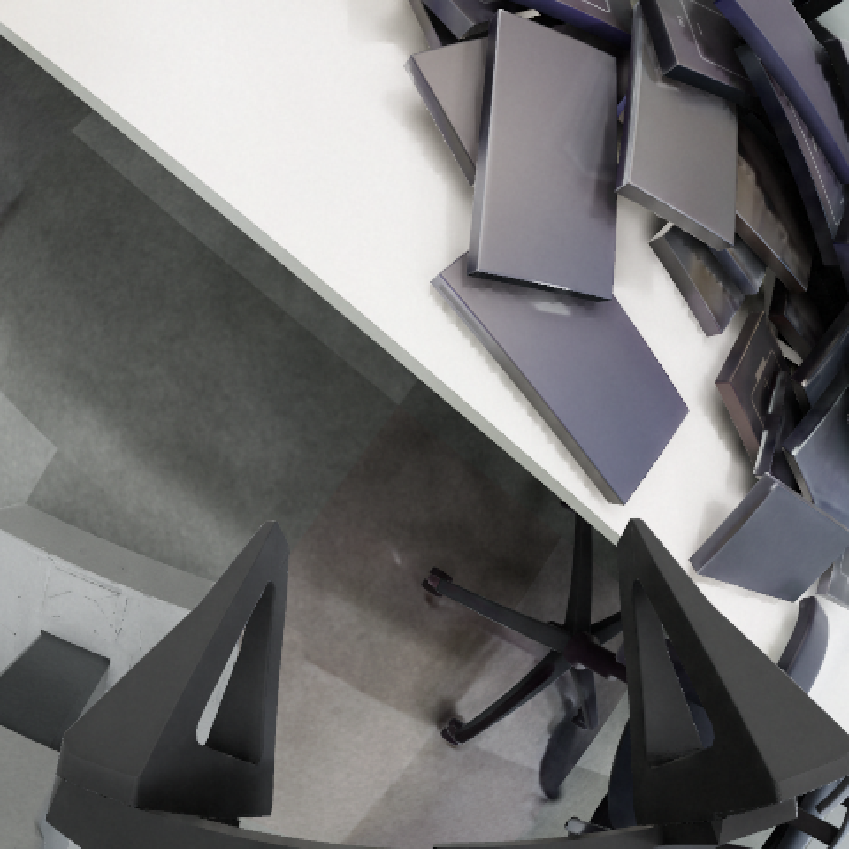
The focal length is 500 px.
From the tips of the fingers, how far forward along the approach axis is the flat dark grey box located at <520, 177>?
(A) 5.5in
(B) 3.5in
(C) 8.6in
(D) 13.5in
(C) 8.6in
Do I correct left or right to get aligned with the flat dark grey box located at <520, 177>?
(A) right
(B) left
(A) right
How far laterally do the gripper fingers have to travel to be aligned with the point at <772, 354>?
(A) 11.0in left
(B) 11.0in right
(B) 11.0in right
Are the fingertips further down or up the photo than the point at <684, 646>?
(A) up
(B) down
(A) up
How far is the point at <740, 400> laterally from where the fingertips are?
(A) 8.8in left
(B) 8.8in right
(B) 8.8in right
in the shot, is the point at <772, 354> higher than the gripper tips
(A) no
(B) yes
(B) yes
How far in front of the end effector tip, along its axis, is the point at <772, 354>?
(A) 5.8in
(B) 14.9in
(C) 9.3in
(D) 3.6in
(C) 9.3in
